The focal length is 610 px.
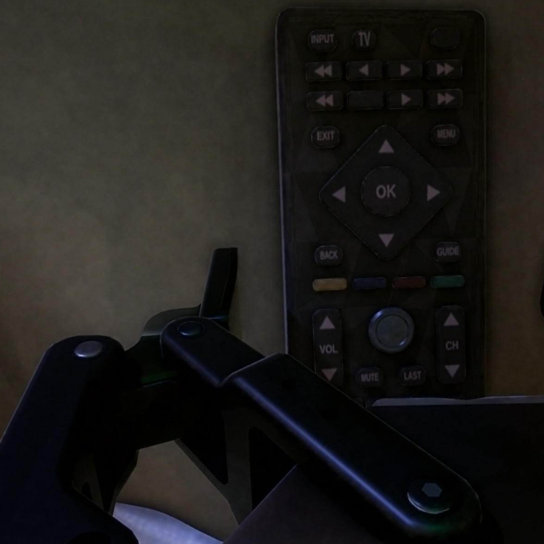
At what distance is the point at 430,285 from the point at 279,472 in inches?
3.18

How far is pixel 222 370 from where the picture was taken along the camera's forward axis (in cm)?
10.2

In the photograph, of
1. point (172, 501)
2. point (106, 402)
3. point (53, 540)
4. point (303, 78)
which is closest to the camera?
point (53, 540)

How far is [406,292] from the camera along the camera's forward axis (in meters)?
0.165

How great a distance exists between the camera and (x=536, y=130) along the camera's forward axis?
176 mm

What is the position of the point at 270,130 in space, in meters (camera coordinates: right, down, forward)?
(0.000, -0.041, 0.177)

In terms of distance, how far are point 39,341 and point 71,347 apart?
0.087 meters

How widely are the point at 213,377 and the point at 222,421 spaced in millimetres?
25

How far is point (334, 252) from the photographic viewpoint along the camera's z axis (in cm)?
16.2

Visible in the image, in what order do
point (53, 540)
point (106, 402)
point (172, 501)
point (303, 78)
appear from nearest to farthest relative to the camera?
point (53, 540)
point (106, 402)
point (303, 78)
point (172, 501)

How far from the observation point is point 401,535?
0.070 m

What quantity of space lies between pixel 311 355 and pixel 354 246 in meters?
0.032

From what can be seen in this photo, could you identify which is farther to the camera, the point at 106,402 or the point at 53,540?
the point at 106,402

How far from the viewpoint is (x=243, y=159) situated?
0.178 m

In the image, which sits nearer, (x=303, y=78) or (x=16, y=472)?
(x=16, y=472)

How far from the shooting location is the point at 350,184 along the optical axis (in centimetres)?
16.0

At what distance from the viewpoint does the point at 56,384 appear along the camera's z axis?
100 mm

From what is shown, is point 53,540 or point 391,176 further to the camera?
point 391,176

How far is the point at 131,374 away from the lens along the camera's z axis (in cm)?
11.2

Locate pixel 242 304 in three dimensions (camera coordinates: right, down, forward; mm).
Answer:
(-8, 9, 162)

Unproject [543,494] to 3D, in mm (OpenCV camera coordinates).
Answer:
(35, 29, 79)

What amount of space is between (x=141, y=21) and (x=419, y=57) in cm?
8.0

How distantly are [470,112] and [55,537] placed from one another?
0.456ft
